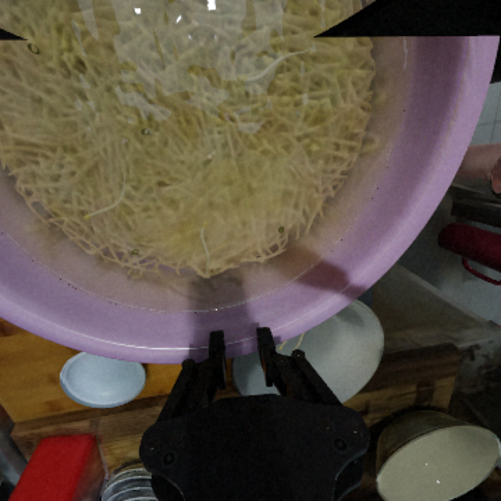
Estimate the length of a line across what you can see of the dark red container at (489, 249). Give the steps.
Physical span ≈ 19.4 cm
Endpoints: (481, 279), (495, 232)
Span in pixels = √((495 - 481)² + (279 - 232)²) = 49 px
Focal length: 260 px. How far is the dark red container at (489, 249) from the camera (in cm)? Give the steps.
Depth = focal length · physical span / span in pixels = 260 · 19.4 / 49 = 102.9 cm
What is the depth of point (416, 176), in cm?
16.9
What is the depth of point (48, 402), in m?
0.35
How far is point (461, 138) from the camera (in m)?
0.15
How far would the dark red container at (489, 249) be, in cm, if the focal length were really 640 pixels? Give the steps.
Depth = focal length · physical span / span in pixels = 640 · 19.4 / 49 = 253.4 cm
